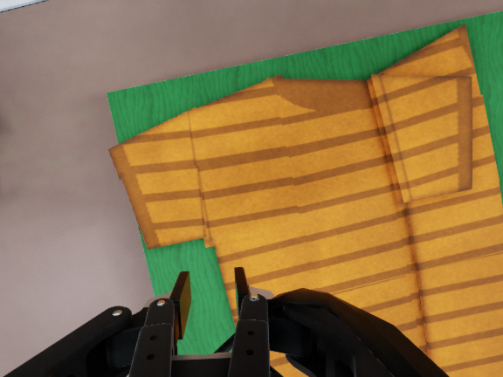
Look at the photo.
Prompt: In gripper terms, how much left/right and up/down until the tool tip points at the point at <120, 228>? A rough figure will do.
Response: left: 5 inches; up: 0 inches

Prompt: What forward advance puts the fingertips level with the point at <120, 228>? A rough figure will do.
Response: roughly 6 inches

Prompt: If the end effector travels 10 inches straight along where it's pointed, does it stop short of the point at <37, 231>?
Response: no

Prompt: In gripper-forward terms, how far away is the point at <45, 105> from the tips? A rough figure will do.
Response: roughly 5 inches

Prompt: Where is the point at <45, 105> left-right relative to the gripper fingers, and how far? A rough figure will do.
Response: left: 8 inches

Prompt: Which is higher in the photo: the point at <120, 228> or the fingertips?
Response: the point at <120, 228>

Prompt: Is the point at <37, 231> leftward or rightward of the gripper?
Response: left

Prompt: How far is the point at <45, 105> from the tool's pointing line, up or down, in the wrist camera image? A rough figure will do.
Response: up: 6 inches

